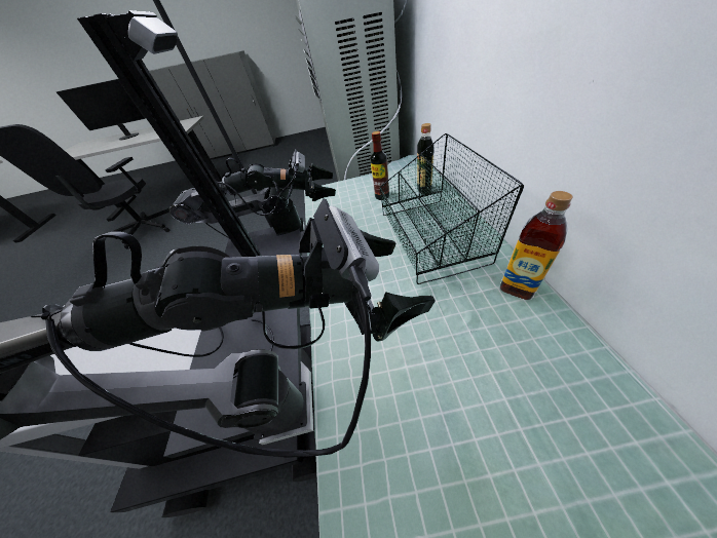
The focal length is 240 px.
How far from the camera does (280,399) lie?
0.389 m

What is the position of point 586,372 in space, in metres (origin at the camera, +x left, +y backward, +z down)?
(-0.429, -0.451, 0.194)

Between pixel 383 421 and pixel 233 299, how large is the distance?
382 mm

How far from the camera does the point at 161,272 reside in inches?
8.72

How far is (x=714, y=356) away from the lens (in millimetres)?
329

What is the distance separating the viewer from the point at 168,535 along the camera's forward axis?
969 millimetres

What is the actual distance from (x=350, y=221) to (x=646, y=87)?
474 mm

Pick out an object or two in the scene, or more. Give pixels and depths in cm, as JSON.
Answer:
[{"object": "cooking wine bottle", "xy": [541, 237], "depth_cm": 45.0}]

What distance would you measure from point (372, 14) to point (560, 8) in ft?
2.375

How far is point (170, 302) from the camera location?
20.4cm

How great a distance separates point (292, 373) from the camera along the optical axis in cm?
51.1

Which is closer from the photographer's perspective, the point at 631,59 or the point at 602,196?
the point at 631,59

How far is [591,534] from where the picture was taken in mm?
323

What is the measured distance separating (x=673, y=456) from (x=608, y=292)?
25.5 cm

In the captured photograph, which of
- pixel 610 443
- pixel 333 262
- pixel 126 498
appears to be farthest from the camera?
pixel 126 498

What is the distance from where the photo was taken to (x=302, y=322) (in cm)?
153.9

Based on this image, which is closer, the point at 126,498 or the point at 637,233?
the point at 637,233

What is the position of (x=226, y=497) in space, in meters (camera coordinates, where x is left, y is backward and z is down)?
(0.535, -1.017, 0.930)
